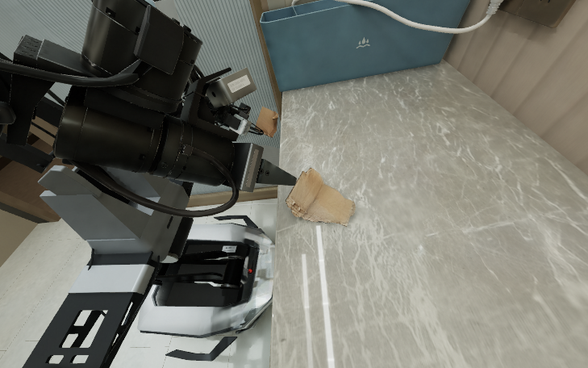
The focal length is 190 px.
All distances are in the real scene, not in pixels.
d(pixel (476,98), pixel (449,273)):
0.447 m
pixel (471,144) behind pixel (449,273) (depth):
0.123 m
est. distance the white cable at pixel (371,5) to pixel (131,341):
1.710 m
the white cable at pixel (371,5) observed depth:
0.445 m
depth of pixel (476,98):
0.455 m
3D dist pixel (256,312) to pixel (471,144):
0.895 m
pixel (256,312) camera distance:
0.801 m
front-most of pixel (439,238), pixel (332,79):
pixel (439,238)
